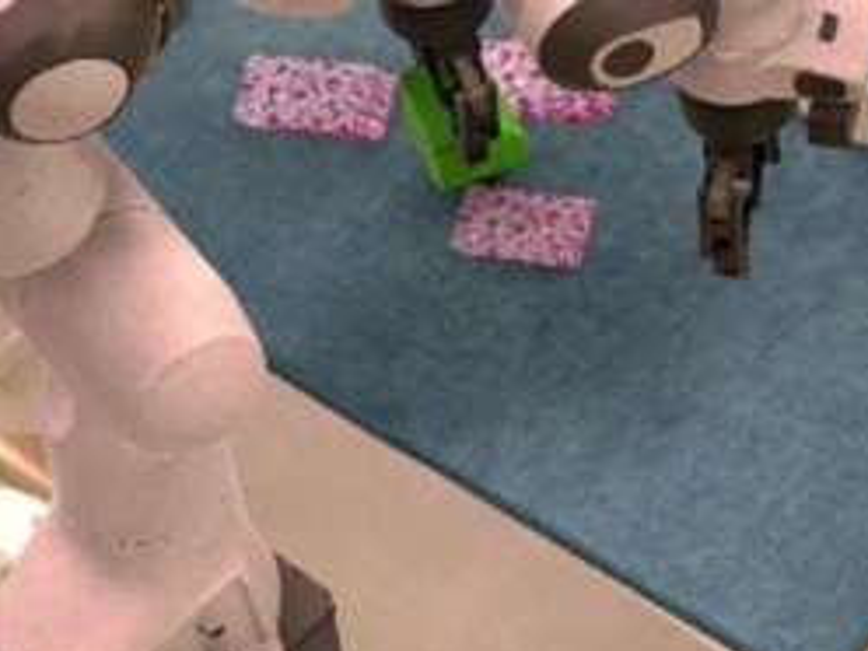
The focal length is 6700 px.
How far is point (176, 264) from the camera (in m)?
3.894
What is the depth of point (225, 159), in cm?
442.6
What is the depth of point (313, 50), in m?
4.472
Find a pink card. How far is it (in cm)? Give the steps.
Position in the image: (565, 232)
Opposite edges: (458, 217), (587, 233)
Apparent size = √((587 - 458)² + (233 - 217)²) = 130 px
Physical size ≈ 8.6 cm
Depth = focal length × physical size / apparent size = 6700 × 8.6 / 130 = 443.2 cm
